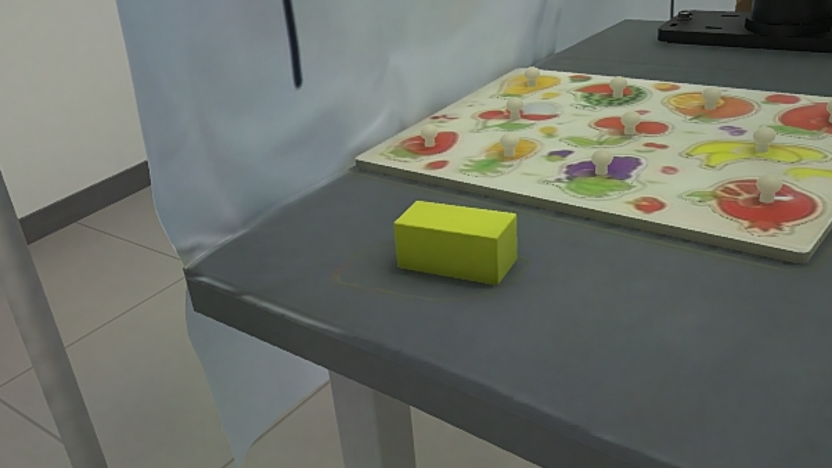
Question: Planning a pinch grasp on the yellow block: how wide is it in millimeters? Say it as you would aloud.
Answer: thirty-eight millimetres

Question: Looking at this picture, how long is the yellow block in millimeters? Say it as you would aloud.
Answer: sixty-three millimetres

